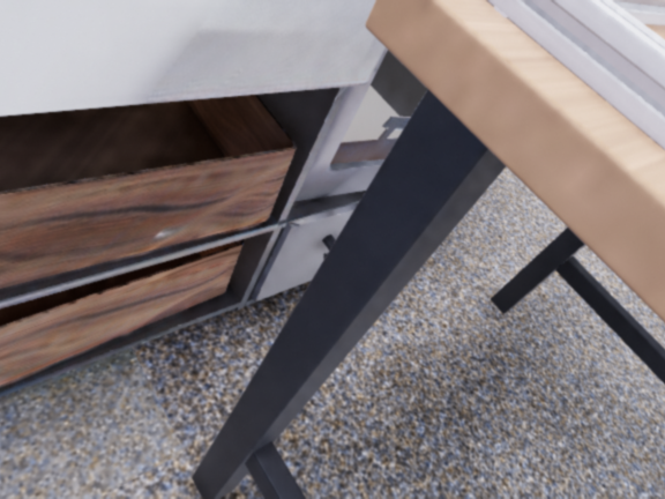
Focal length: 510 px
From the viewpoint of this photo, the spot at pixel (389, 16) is 18.5 cm away.
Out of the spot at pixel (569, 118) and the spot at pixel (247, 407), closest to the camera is the spot at pixel (569, 118).
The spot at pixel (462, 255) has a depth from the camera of 96.8 cm.
